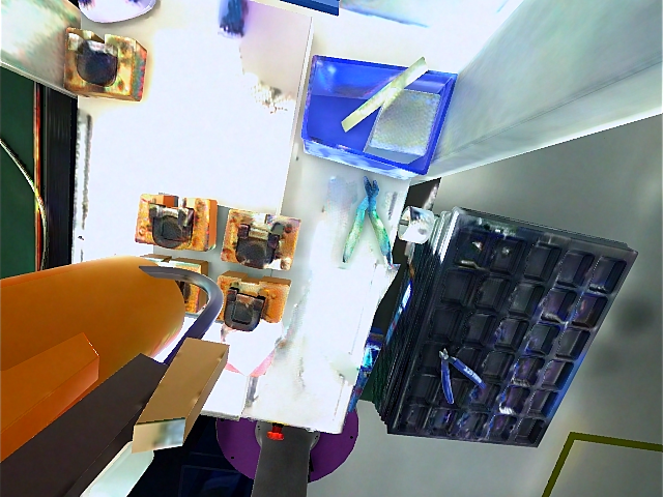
Between the thin reddish-brown strip near 36,130 and the spot at 383,378, what's closest to the camera? Tell me briefly. The thin reddish-brown strip near 36,130 is closer.
Find which of the orange jig near 244,291 and the spot at 288,436 lies farther from the camera. Tell me briefly. The spot at 288,436 is the more distant one.
In terms of depth, which comes first from the camera: the spot at 124,304 or the spot at 442,308? Tell me briefly. The spot at 124,304 is closer.
the camera and the spot at 217,83 more than 20 centimetres apart? Return a boolean. true
What's the spatial distance between the thin reddish-brown strip near 36,130 and the orange jig near 244,291? Tell me briefly. I'd say 34.4 centimetres.
So how far is the spot at 383,378 from the spot at 217,83? Tell me briefly. It comes to 62.0 centimetres.
Can you estimate how far the spot at 442,308 is from the spot at 124,304? Tell me briefly. I get 44.3 centimetres.
please estimate depth for the spot at 63,67
Tell me briefly. Roughly 28.1 centimetres.
